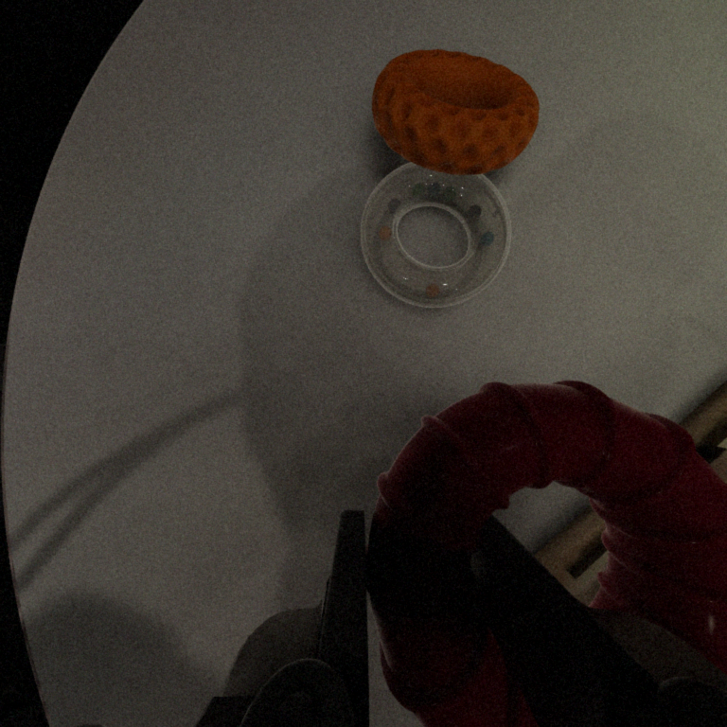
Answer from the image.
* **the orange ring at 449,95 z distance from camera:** 13.6 centimeters
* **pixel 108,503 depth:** 12.5 centimeters
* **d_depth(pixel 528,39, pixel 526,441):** 10.8 centimeters
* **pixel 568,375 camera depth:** 13.7 centimeters
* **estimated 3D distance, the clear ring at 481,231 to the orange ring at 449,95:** 8.8 centimeters
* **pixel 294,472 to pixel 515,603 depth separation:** 8.4 centimeters
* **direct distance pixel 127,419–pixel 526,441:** 18.5 centimeters
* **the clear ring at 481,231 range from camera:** 12.5 centimeters
